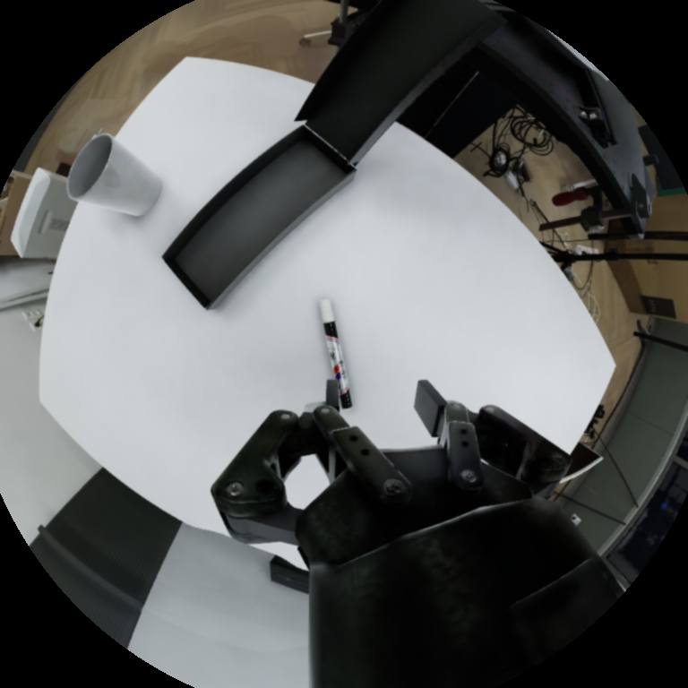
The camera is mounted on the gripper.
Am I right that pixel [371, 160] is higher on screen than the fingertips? yes
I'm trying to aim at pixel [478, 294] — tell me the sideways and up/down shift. right 0.179 m, then up 0.055 m
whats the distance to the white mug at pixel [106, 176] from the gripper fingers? 0.342 m
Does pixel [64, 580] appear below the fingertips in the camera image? yes
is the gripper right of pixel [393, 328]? no
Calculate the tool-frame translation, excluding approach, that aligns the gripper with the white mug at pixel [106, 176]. left 0.269 m, then up 0.206 m
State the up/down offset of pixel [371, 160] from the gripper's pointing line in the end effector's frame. up 0.234 m
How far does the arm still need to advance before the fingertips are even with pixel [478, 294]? 0.174 m
